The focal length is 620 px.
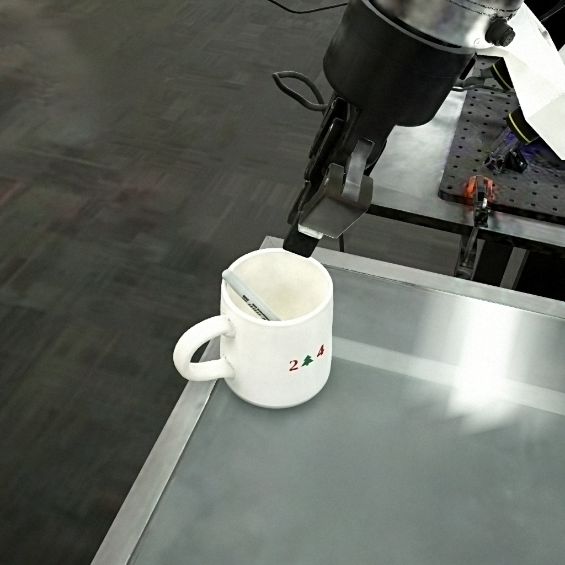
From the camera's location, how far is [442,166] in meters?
0.832

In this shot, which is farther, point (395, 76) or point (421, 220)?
point (421, 220)

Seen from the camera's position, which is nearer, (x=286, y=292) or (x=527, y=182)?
(x=286, y=292)

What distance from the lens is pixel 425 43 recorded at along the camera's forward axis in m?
0.311

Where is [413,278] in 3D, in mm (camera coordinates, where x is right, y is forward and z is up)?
(138, 651, 4)

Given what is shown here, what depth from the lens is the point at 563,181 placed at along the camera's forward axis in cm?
79.2

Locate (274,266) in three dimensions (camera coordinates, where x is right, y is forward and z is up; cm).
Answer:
(-0.7, 53.4, 1.4)

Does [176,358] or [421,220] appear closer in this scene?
[176,358]

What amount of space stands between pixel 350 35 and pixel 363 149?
62mm

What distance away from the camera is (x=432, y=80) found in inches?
12.85

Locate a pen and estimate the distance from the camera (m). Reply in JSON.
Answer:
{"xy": [266, 314], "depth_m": 0.507}

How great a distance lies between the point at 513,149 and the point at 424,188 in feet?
0.422

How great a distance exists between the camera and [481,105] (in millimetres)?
935

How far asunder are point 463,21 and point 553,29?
94.7 cm

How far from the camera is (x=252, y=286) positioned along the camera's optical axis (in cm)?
54.3

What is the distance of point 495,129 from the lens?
883 mm

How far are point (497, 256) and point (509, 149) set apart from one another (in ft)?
3.523

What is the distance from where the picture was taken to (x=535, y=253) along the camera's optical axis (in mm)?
826
